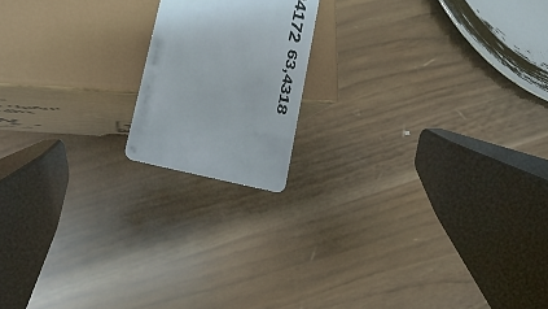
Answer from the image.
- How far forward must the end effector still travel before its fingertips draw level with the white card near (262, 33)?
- 58mm.
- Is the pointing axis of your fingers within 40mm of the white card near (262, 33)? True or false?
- true
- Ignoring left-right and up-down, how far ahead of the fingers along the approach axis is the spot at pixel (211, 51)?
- Approx. 52mm.
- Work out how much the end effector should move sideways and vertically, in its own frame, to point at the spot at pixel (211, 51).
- Shift 6mm to the left and 12mm up.
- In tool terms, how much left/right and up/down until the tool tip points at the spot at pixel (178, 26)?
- It needs 17mm to the left and 20mm up.
